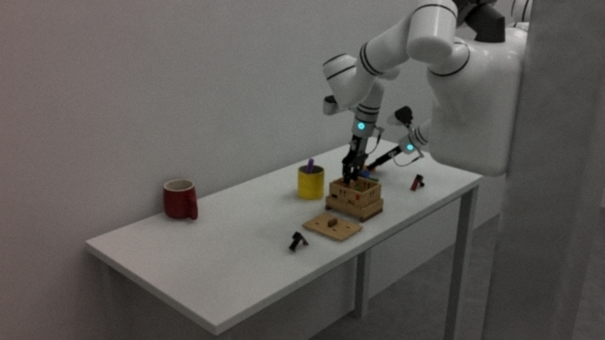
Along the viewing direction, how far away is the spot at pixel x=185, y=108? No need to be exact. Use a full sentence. Seen from the camera, the spot at pixel x=185, y=108 lies at a depth of 1.6 m.
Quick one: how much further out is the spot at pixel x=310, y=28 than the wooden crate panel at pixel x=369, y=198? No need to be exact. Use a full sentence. Taking the wooden crate panel at pixel x=369, y=198 as the reference, the spot at pixel x=310, y=28 is farther away by 0.3 m.
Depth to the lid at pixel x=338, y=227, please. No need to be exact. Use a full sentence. The range from the camera to the lid at pixel x=338, y=227 is 1.6 m.
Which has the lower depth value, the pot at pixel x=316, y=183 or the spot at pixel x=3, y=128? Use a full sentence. Of the pot at pixel x=316, y=183 and the spot at pixel x=3, y=128, the lower depth value goes to the spot at pixel x=3, y=128.
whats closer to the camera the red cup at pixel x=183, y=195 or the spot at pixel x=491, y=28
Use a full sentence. Between the red cup at pixel x=183, y=195 and the spot at pixel x=491, y=28, the one closer to the camera is the spot at pixel x=491, y=28.
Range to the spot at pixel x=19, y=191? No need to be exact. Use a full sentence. Along the camera's viewing axis, the spot at pixel x=19, y=191 is 1.4 m out.
